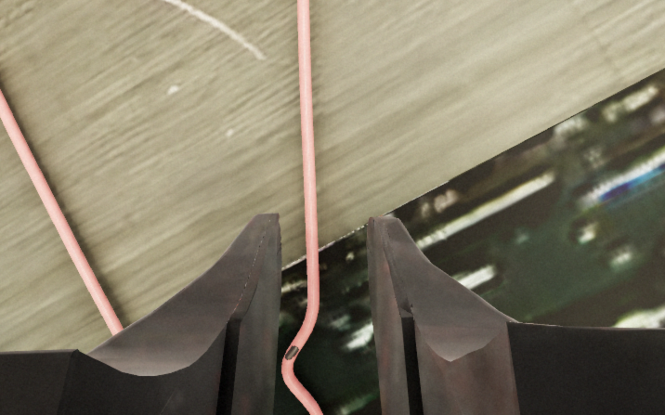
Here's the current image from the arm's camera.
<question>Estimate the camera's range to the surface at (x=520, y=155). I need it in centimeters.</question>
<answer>~17.6 centimeters</answer>
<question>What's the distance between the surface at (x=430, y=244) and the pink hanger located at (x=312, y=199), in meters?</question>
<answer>~0.039 meters</answer>
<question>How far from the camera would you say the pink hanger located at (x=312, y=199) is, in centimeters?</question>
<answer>~18.2 centimeters</answer>
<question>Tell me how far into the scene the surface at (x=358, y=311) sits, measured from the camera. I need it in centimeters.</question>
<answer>~18.7 centimeters</answer>
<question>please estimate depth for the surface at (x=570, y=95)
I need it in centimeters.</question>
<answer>~17.5 centimeters</answer>
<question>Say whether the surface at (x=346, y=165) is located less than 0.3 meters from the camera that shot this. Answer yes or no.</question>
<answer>yes</answer>
